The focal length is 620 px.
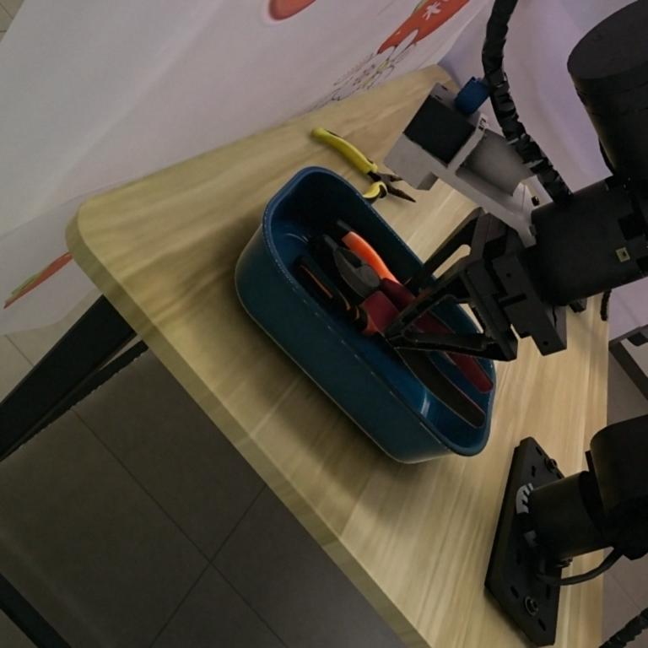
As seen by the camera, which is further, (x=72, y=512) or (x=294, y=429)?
(x=72, y=512)

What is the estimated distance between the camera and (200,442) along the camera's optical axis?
1.306m

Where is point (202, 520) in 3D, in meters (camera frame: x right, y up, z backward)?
(-0.238, -0.383, -1.218)

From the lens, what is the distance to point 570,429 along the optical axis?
75.7 centimetres

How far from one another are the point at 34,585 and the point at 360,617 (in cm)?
71.6

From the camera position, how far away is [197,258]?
0.441 m

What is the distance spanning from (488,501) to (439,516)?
0.270 feet

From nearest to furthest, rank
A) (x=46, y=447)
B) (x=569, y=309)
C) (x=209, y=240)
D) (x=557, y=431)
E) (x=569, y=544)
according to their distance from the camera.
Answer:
(x=209, y=240)
(x=569, y=544)
(x=557, y=431)
(x=569, y=309)
(x=46, y=447)

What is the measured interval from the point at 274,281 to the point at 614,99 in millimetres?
225

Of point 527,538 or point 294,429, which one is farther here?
point 527,538

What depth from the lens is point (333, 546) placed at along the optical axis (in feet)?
1.339

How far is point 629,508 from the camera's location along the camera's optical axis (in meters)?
0.458

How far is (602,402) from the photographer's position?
2.898 ft

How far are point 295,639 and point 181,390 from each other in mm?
554

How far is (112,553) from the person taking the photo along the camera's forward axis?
3.493 ft

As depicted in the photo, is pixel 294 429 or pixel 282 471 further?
pixel 294 429

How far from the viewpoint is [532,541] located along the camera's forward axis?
1.707 ft

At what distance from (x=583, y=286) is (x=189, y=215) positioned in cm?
27.5

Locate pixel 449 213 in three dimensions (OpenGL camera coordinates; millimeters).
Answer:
(166, 146, -827)

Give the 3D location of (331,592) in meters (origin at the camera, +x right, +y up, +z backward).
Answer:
(0.016, -0.583, -1.352)

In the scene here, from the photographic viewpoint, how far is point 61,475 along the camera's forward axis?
1.069 m

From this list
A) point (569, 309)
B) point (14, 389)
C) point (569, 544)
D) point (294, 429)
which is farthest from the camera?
point (569, 309)

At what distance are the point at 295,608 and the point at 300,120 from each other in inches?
39.46
